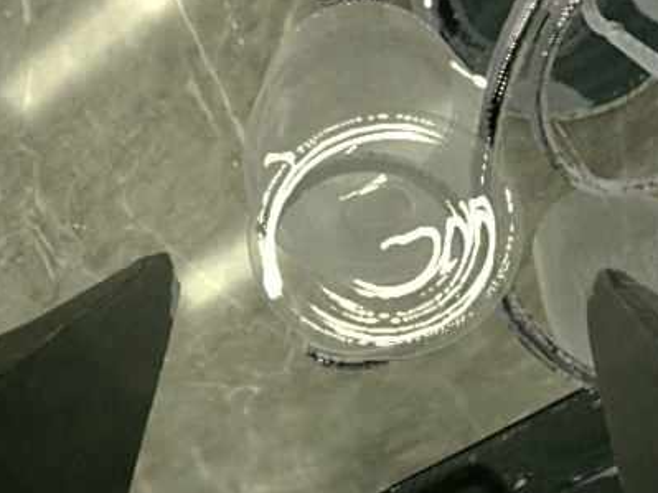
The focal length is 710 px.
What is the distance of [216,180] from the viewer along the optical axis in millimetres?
399

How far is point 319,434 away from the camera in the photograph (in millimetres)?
477

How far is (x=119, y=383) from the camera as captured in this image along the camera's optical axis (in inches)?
4.93

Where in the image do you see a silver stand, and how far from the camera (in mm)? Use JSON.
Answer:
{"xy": [586, 25], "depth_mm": 327}

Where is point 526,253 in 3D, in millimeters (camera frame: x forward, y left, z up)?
(408, -115, -3)

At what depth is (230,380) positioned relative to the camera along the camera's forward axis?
0.461 meters

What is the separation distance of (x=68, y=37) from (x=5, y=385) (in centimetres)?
31.6

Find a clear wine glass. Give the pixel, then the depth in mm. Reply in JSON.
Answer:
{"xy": [368, 254], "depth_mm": 143}

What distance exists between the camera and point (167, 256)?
0.475 ft

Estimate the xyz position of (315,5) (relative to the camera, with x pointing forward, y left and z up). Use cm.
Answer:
(35.2, 0.6, 12.2)

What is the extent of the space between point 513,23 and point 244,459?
0.419m

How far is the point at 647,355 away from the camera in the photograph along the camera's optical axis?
11.0 cm

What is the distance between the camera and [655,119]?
368 mm

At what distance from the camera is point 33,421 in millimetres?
100
